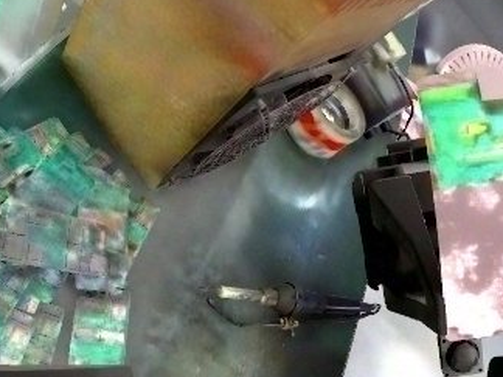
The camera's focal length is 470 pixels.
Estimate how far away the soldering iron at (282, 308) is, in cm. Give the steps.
Actual size ≈ 3.8 cm
Endpoints: (279, 327), (287, 282)
Apparent size = √((287 - 279)² + (327 - 282)²) = 46 px
Distance from the camera = focal length × actual size / apparent size = 470 × 3.8 / 46 = 38.8 cm
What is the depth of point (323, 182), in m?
0.499
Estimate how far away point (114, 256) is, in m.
0.323
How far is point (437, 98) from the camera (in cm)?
13.2
